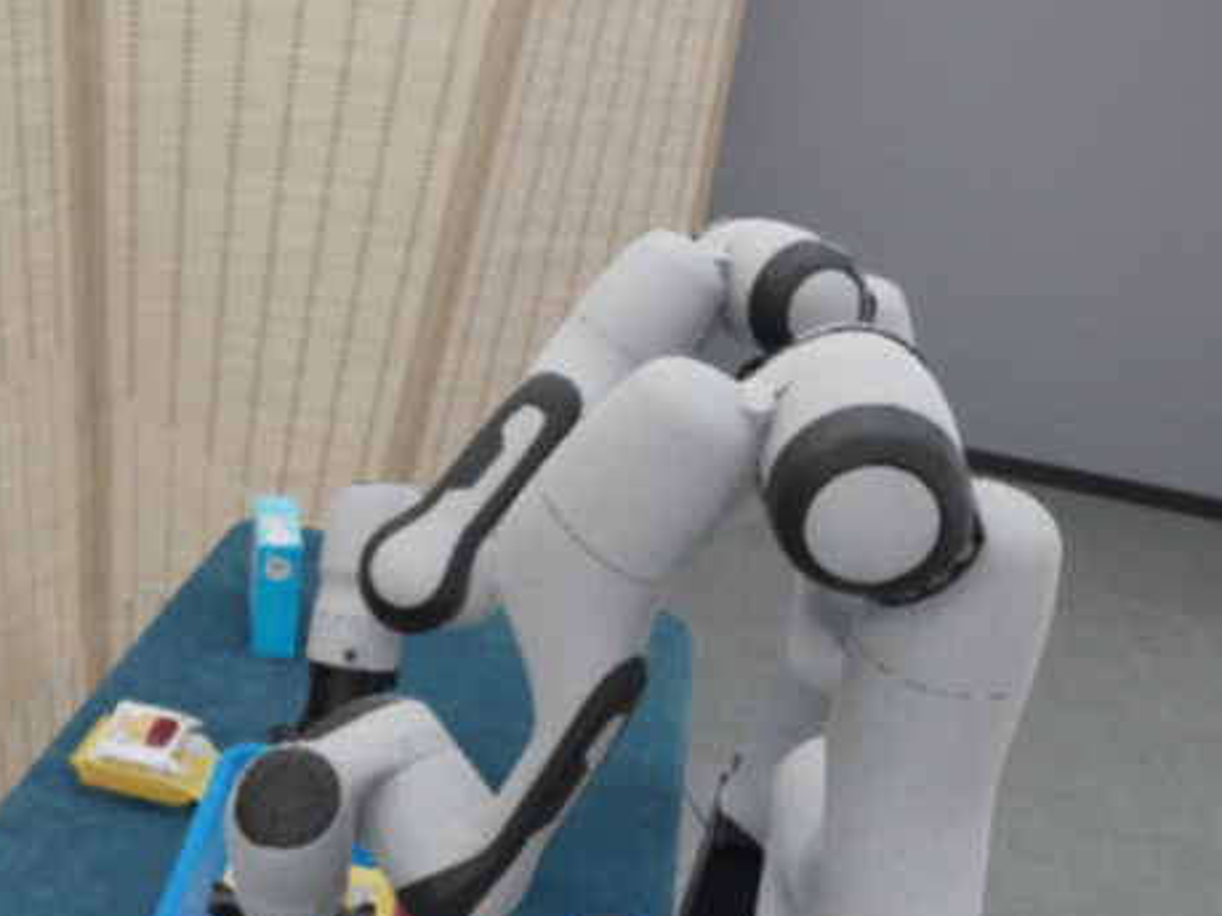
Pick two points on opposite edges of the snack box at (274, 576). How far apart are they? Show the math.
True span ≈ 21.1 cm
Edge pixels: (270, 657), (280, 495)
Span in the image = sqrt((280 - 270)^2 + (657 - 495)^2) = 162 px
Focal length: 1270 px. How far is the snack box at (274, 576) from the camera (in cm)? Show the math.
Distance = focal length * true span / span in the image = 1270 * 21.1 / 162 = 165.4 cm
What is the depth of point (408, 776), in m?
0.868
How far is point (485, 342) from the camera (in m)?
2.180
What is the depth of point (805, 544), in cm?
66.3
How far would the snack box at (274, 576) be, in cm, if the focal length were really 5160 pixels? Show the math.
Distance = focal length * true span / span in the image = 5160 * 21.1 / 162 = 672.1 cm
